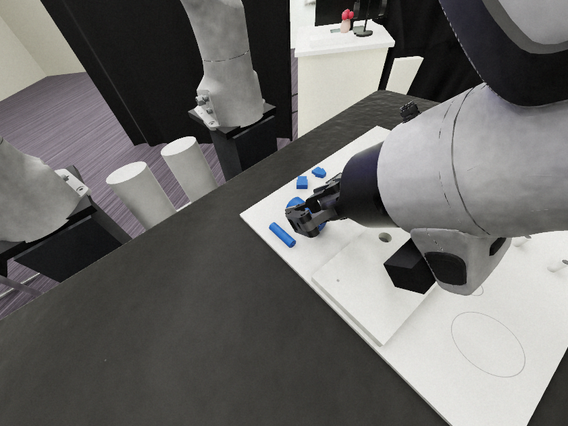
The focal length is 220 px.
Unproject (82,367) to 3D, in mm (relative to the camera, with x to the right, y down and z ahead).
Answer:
(-249, 192, 229)

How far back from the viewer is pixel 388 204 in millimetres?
159

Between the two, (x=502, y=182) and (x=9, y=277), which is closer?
(x=502, y=182)

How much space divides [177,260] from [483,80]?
0.362 meters

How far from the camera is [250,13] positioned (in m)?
1.338

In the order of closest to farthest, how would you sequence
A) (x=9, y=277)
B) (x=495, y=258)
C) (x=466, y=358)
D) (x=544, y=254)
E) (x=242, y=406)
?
1. (x=495, y=258)
2. (x=242, y=406)
3. (x=466, y=358)
4. (x=544, y=254)
5. (x=9, y=277)

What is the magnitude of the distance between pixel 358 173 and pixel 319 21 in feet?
5.996

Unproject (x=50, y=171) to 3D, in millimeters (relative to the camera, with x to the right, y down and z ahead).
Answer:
(-433, -74, 367)

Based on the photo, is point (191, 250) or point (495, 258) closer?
point (495, 258)

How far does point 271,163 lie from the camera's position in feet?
1.580

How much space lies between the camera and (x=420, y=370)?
0.225 metres

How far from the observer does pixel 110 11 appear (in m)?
1.316

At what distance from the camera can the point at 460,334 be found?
0.813 ft

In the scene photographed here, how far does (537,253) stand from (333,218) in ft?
0.952

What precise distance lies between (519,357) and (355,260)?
174 mm

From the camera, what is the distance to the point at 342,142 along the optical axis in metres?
0.515

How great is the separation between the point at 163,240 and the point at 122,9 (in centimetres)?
175.1

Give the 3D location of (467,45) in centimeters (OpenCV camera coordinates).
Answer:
(7.2, -6.6, 10.3)

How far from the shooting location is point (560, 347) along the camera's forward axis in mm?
240

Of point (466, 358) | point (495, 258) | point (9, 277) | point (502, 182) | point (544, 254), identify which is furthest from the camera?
point (9, 277)

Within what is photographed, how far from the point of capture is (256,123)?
60.2cm

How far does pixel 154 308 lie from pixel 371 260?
30.2 cm
